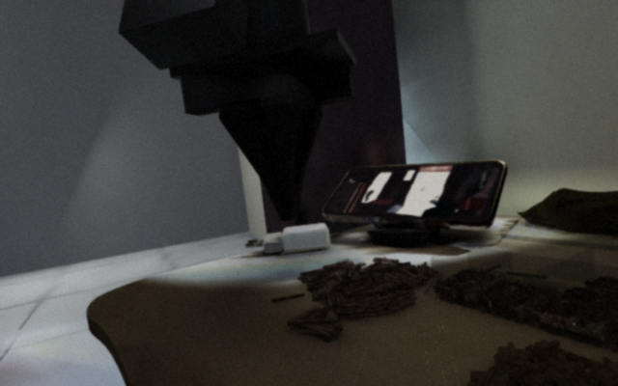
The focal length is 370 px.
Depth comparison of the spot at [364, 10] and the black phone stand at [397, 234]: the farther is the spot at [364, 10].
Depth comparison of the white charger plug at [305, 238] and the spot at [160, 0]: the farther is the white charger plug at [305, 238].
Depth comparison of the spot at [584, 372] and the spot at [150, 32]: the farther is the spot at [150, 32].
